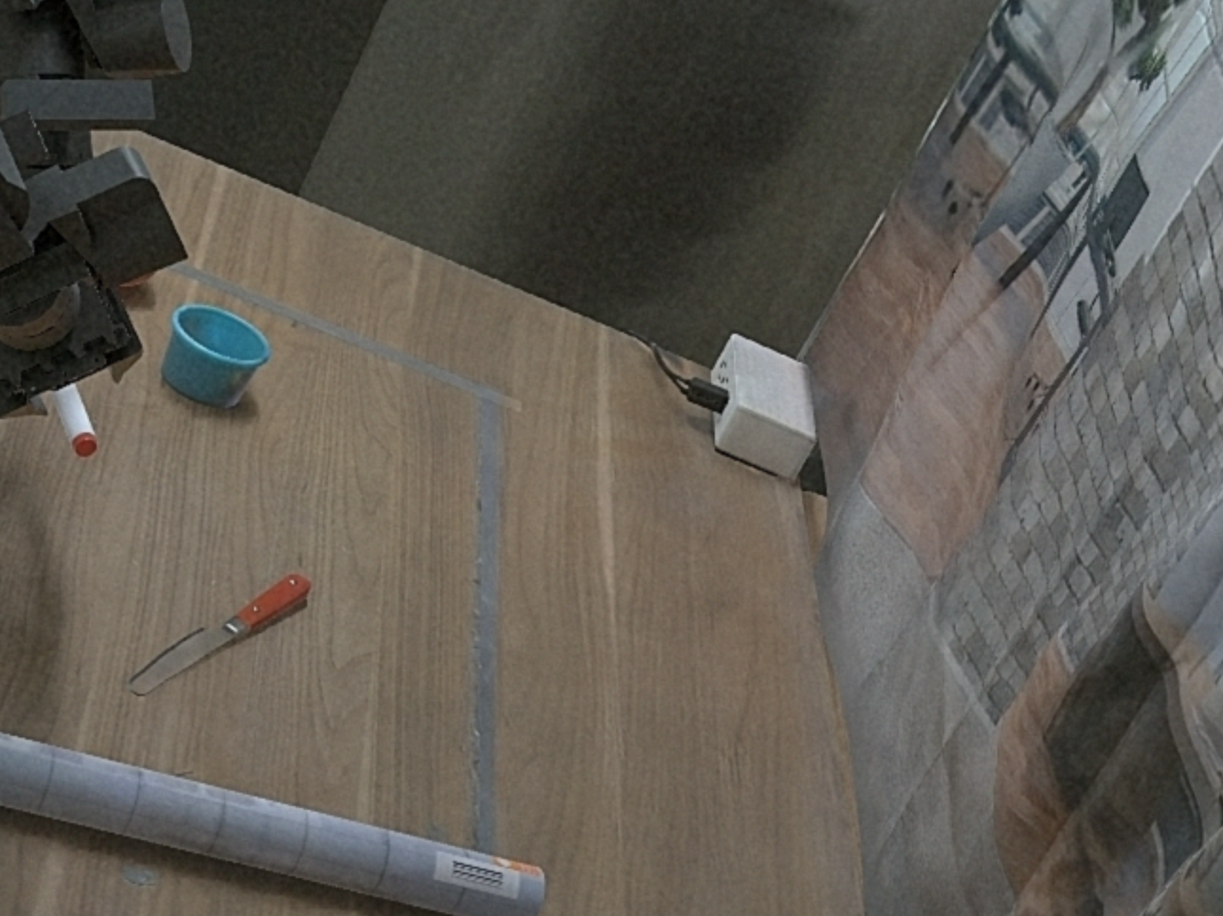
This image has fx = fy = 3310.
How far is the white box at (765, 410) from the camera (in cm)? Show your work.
Actual size ~ 10.9 cm
Edges: (692, 378), (815, 432)
Size in the image = sqrt((815 - 692)**2 + (432 - 378)**2) = 134 px
Distance from the camera = focal length * actual size / size in the image = 3310 * 10.9 / 134 = 269.2 cm
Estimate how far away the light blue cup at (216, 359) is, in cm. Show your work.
Actual size ~ 6.4 cm
Edges: (170, 337), (251, 377)
Size in the image = sqrt((251 - 170)**2 + (377 - 337)**2) = 90 px
Distance from the camera = focal length * actual size / size in the image = 3310 * 6.4 / 90 = 235.4 cm
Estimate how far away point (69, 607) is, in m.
2.04
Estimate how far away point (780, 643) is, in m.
2.42
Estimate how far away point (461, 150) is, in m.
3.96
